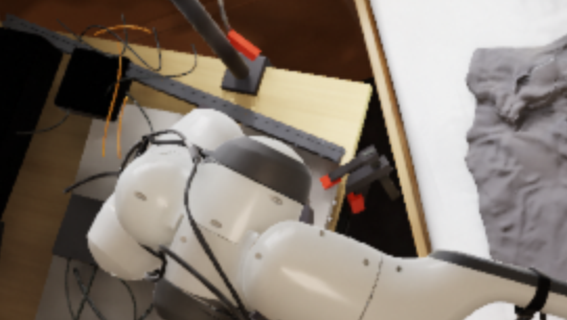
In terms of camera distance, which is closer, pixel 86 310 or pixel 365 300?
pixel 365 300

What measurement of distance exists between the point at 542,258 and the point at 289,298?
0.843 meters

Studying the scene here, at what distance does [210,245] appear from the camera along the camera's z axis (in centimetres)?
100.9

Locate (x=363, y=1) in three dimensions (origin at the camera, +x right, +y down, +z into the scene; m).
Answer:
(0.164, -0.328, 2.119)

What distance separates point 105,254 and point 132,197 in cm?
26.7

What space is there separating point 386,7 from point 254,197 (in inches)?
37.97

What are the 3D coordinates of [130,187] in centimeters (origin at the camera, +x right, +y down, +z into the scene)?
(-15.8, 2.8, 107.7)

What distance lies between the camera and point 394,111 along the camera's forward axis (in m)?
2.045

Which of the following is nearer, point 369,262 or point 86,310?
point 369,262

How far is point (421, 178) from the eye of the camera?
1787 millimetres

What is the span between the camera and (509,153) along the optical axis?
1.733 metres

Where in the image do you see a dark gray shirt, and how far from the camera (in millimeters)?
[563, 216], 1676 millimeters

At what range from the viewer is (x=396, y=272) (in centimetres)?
96.0

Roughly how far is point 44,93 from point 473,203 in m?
0.808

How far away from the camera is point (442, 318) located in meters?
0.955

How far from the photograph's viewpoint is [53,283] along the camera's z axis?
1.802m

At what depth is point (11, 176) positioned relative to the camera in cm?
187.6
